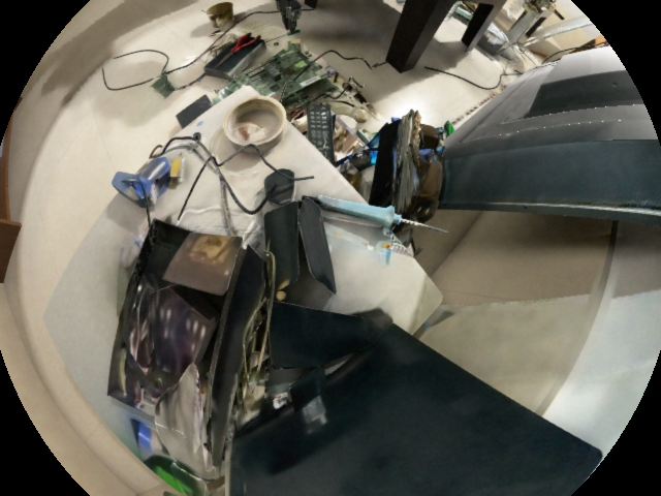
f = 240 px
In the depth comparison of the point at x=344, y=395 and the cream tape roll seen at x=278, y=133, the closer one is the point at x=344, y=395.
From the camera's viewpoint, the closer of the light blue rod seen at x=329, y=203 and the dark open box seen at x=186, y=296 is the dark open box.
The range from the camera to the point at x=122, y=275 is 0.260 metres.
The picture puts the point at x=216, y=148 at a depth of 0.298 metres.
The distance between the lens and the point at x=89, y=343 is 0.234 metres.
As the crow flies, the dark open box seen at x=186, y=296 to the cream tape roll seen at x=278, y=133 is 0.233 metres.
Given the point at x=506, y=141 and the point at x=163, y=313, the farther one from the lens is the point at x=506, y=141.
